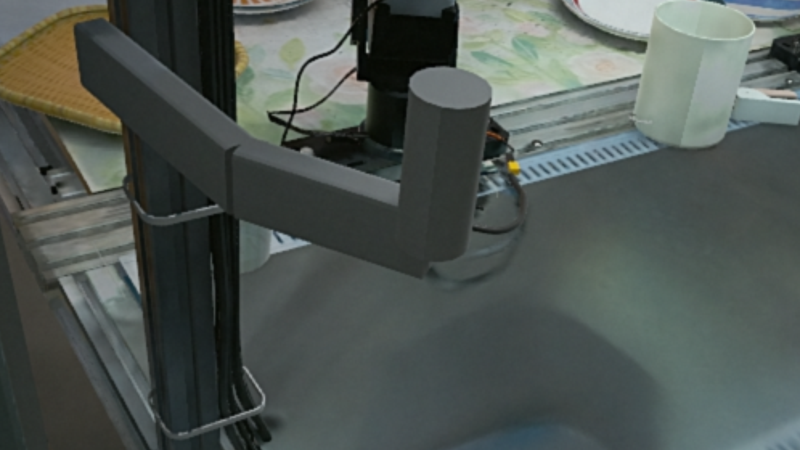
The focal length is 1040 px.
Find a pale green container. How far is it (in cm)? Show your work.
Pixel: (685, 44)
Edge pixels: (673, 146), (709, 1)
Span in the image = sqrt((709 - 673)^2 + (146 - 1)^2) = 149 px
True span ≈ 14.4 cm
Distance = focal length * true span / span in the image = 1040 * 14.4 / 149 = 100.5 cm
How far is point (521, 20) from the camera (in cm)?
117.0
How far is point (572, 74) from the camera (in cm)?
108.8
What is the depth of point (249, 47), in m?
1.039
